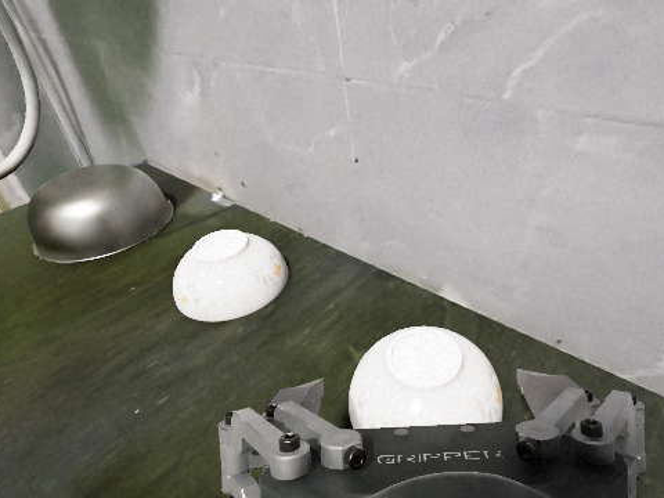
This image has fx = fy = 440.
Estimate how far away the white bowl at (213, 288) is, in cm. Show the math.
True span ≈ 8.2 cm
Edges: (175, 301), (277, 250)
Span in pixels = √((277 − 175)² + (301 − 250)²) = 114 px
Distance from the camera = focal length × true span / span in pixels = 440 × 8.2 / 114 = 31.6 cm
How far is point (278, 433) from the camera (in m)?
0.12
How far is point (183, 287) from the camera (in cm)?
31.5
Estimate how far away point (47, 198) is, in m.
0.38
